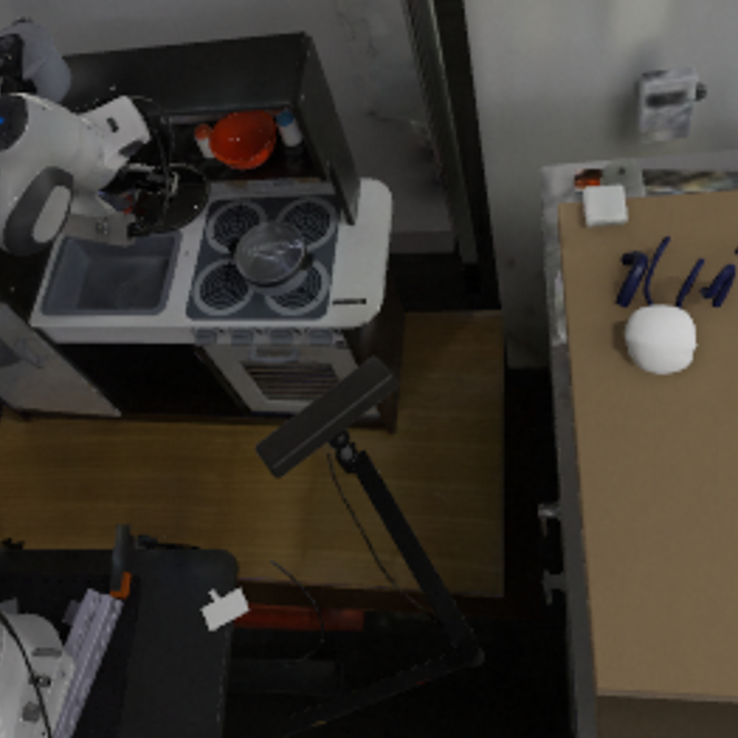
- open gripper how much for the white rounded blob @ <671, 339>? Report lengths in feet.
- 0.2 ft
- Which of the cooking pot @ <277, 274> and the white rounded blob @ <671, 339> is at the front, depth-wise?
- the white rounded blob
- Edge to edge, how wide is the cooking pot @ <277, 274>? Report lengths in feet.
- 0.4 ft
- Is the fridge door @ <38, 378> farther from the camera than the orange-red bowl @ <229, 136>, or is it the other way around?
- the fridge door
